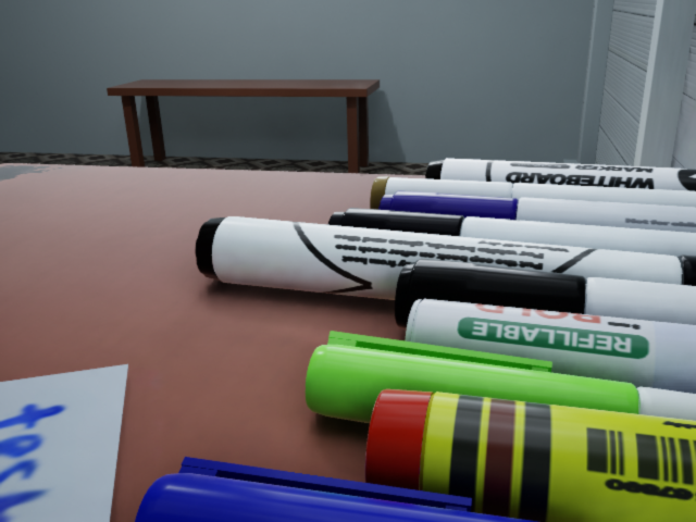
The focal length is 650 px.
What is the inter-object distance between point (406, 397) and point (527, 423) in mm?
16

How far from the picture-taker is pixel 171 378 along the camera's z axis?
0.124m

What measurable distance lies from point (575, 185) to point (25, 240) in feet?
0.546

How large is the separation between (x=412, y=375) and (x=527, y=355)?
2.1 centimetres

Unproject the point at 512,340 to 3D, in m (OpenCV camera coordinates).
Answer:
(0.027, 0.013, 0.109)

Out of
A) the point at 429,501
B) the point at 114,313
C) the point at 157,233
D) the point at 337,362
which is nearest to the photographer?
the point at 429,501

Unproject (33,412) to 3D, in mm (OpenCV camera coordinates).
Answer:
(-54, 26, 111)

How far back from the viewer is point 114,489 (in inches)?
3.77

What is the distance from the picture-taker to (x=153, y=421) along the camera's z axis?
0.365 ft

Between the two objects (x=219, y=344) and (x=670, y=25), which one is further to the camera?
(x=670, y=25)

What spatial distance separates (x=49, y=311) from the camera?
152 millimetres

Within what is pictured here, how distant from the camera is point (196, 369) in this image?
4.98 inches

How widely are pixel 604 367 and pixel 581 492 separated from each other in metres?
0.032

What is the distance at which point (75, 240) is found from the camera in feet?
0.646

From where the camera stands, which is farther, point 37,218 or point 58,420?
point 37,218

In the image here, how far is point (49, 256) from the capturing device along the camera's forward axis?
0.186 m

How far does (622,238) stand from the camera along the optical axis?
0.474ft

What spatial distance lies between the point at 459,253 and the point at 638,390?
0.052 metres

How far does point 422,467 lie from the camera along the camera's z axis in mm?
82

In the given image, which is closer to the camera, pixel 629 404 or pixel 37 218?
pixel 629 404

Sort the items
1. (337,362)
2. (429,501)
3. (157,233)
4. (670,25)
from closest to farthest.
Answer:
(429,501) < (337,362) < (157,233) < (670,25)

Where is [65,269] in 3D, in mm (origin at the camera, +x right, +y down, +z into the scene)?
(-76, 2, 176)

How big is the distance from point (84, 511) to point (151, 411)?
0.026m
